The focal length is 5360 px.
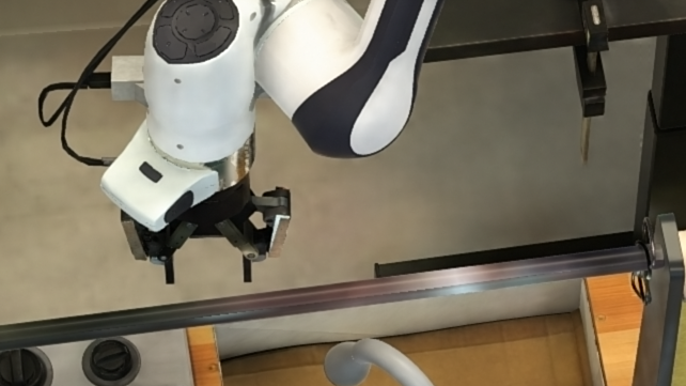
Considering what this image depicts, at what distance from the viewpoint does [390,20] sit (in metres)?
4.180

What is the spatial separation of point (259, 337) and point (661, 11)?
17.70 inches

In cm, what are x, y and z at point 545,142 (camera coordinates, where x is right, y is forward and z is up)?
(20.1, 533.7, 5.0)

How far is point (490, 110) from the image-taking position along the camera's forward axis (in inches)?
210.79

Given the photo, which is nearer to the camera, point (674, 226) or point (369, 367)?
point (674, 226)

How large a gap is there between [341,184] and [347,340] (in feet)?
2.116

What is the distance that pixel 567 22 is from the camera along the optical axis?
4585mm

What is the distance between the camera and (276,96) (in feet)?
13.971

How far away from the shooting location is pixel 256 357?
15.344 ft

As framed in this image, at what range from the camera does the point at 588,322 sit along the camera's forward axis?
4641mm

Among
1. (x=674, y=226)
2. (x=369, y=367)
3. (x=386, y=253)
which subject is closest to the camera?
(x=674, y=226)

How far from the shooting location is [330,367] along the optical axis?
14.515 feet

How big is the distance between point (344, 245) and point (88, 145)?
27.8 centimetres

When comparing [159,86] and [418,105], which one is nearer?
[159,86]

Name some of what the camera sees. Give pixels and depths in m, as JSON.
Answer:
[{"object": "stove knob", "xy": [27, 373], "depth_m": 4.549}, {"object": "grey faucet", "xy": [353, 357], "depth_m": 4.386}]

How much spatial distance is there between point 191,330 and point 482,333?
26.6 centimetres

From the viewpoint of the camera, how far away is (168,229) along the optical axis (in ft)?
14.552

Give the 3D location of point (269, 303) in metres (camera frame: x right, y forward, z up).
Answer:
(-0.055, 4.051, -0.083)
